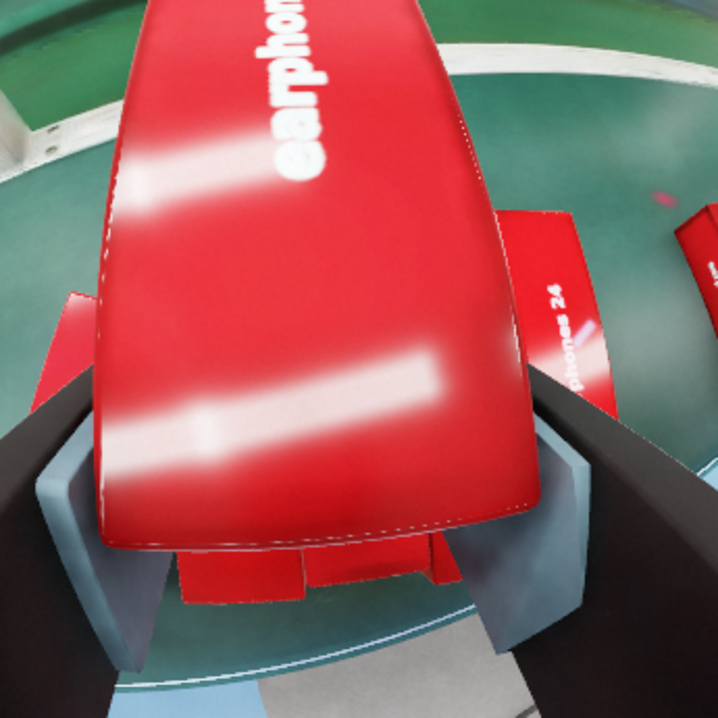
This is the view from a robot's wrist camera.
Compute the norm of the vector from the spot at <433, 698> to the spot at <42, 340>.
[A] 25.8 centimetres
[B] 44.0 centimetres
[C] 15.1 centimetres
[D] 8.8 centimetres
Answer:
[B]
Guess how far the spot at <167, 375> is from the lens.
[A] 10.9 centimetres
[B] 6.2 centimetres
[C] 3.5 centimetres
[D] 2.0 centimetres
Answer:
[C]
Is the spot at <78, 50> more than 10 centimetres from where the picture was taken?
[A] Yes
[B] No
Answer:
[A]
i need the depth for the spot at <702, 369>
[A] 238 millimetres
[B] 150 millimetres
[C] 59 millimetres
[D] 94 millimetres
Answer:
[A]
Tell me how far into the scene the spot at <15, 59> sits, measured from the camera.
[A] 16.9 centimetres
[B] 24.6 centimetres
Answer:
[B]
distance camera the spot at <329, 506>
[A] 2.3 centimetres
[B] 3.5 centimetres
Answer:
[B]
